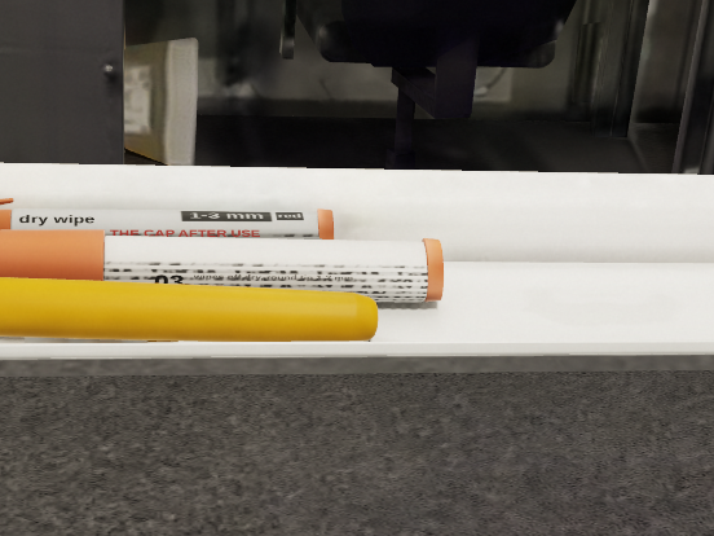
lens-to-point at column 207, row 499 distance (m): 1.63
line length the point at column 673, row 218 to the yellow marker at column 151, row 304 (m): 0.18
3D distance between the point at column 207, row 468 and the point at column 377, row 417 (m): 0.29
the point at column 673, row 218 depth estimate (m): 0.40
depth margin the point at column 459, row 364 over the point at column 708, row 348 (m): 1.71
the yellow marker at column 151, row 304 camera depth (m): 0.31
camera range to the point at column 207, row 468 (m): 1.70
